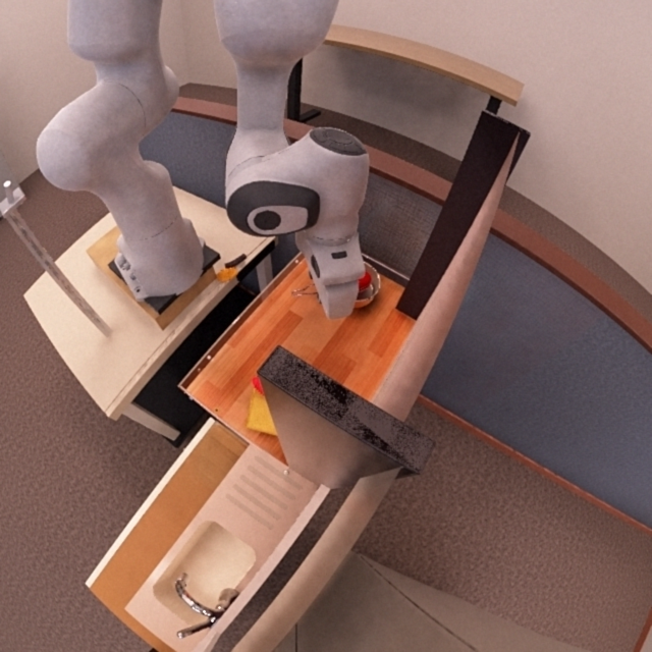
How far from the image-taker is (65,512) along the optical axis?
0.685 meters

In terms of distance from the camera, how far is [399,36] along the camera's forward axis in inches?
54.66

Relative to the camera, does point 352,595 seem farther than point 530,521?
No

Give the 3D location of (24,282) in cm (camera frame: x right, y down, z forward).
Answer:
(-154.8, -22.3, 111.1)

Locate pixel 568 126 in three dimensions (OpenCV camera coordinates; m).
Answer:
(1.444, -1.183, 1.240)

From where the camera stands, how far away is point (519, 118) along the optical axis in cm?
141.2

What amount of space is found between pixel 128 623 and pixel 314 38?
0.863 m

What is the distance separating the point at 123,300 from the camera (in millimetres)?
604

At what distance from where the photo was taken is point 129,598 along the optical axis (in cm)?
34.4

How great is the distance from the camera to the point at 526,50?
3.456 ft

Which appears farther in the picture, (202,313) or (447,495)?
(447,495)

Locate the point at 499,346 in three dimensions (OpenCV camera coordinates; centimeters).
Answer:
(37.8, 4.5, 62.4)

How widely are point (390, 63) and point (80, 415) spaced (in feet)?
8.300

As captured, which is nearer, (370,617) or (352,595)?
(370,617)

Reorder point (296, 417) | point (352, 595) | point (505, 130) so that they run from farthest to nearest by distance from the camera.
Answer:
point (352, 595)
point (505, 130)
point (296, 417)

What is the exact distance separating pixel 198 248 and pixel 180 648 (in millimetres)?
697

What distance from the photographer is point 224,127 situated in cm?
58.7

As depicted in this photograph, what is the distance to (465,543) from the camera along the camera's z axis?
30.61 inches

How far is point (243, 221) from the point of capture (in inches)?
13.59

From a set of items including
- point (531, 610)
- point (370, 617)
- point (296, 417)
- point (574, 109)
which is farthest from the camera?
point (574, 109)

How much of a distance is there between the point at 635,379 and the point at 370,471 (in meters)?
0.685

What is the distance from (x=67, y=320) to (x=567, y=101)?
2431mm

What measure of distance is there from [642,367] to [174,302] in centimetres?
92.8
